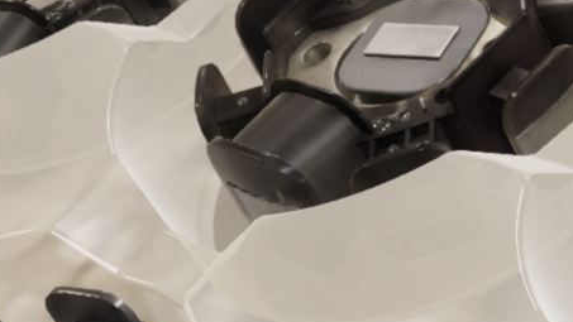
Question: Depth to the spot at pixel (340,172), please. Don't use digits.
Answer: Forty-two centimetres.

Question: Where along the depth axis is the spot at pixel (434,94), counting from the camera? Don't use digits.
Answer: Forty-two centimetres.

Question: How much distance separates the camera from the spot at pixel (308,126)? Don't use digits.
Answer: Forty-two centimetres.

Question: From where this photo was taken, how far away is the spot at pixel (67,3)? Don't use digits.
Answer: Fifty centimetres.

